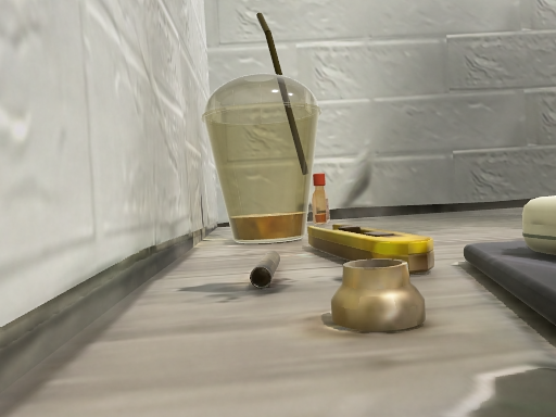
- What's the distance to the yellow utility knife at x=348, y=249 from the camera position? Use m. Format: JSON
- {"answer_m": 0.229}
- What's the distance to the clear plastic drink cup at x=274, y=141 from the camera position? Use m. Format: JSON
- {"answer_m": 0.337}
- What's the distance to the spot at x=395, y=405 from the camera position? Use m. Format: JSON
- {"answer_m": 0.075}
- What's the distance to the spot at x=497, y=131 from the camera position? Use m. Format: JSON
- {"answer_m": 0.618}
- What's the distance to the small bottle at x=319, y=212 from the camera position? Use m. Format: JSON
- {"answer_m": 0.534}
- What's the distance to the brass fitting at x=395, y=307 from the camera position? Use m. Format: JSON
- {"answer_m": 0.113}
